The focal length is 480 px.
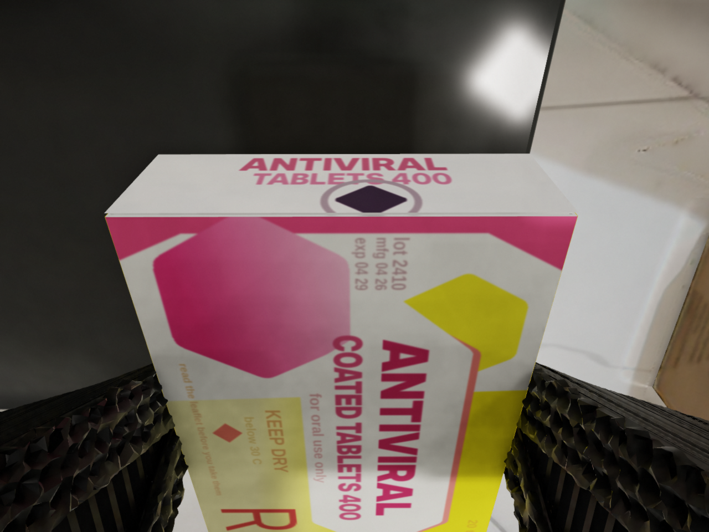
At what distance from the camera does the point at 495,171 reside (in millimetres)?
85

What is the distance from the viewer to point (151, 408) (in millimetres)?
90

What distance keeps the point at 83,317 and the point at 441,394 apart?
0.14 meters

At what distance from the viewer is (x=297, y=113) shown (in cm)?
13.3

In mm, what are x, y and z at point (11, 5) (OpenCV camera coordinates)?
(-85, -64, 119)

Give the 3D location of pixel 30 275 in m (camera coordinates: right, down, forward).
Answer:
(-0.108, 0.003, 0.160)

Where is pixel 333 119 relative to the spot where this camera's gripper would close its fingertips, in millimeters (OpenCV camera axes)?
(-4, -68, 14)

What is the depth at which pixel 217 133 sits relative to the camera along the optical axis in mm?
136

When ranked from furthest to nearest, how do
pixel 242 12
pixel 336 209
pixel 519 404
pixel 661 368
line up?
pixel 661 368 → pixel 242 12 → pixel 519 404 → pixel 336 209

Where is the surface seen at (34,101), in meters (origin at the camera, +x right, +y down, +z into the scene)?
(-0.087, -0.045, 0.131)

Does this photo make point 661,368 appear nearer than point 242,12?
No

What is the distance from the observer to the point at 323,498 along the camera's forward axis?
115 millimetres

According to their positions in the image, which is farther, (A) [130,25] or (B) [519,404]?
(A) [130,25]

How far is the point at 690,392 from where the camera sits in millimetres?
689

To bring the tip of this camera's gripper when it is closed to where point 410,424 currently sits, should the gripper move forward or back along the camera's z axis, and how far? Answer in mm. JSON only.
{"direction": "back", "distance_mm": 21}

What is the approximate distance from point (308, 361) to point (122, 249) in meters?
0.04

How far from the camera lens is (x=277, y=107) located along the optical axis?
0.434ft

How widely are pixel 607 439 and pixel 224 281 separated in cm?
6.1

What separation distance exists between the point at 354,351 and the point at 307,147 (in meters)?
0.07

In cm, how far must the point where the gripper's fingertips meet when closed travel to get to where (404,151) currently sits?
6.5

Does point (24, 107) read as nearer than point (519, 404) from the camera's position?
No

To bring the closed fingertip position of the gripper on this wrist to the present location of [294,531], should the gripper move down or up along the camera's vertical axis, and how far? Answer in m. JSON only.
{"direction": "down", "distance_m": 0.041}

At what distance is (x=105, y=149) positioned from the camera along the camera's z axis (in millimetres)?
138

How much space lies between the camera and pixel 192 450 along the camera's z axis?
10.4 cm

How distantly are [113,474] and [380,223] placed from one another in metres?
0.06

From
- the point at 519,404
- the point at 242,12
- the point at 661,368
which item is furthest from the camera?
the point at 661,368

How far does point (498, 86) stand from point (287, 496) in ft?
0.39
